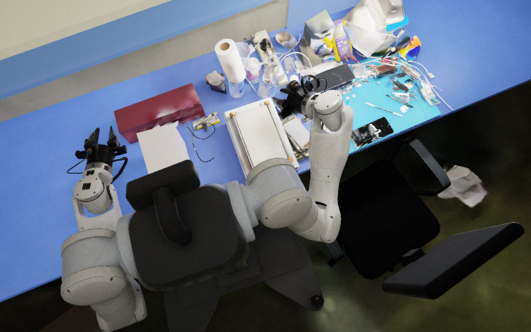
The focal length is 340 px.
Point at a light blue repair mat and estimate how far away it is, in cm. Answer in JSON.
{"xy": [377, 92], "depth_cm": 136.4}
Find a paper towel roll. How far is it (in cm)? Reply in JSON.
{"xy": [232, 61], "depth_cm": 112.5}
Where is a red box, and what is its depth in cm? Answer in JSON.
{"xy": [161, 111], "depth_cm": 121.7}
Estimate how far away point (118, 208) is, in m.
0.958
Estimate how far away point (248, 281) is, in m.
1.741
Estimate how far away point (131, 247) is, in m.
0.625
